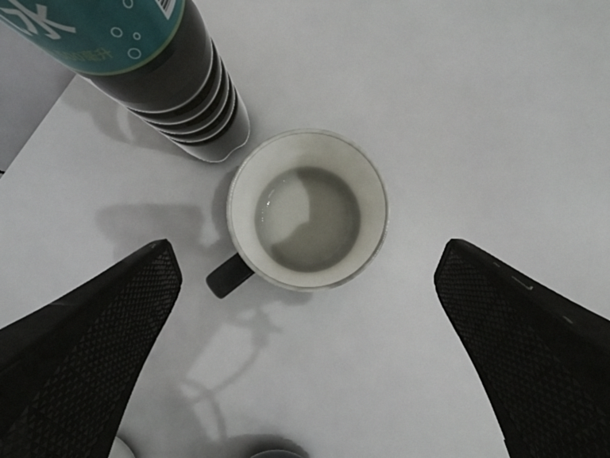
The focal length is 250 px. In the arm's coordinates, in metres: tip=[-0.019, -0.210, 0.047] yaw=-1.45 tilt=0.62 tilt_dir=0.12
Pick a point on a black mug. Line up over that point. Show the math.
Black mug: pixel (318, 213)
Where the gripper would land: (306, 245)
Gap right in the image ~ 0.009 m
Gap up in the image ~ 0.027 m
Image right, in the arm's axes = (cos(yaw), sin(yaw)) = (cos(-1.45), sin(-1.45)) = (0.121, -0.993)
Image up, in the arm's axes = (-sin(yaw), cos(yaw)) = (0.993, 0.121)
Move = gap right * image right + gap up * image up = 0.009 * (0.121, -0.993) + 0.027 * (0.993, 0.121) = (0.028, -0.006) m
Goal = tip + move = (-0.019, -0.210) + (0.028, -0.006) = (0.009, -0.216) m
Length of the move = sqrt(0.028**2 + (-0.006)**2) = 0.029 m
Lined up already (within 0.02 m)? 0.029 >= 0.02, so no
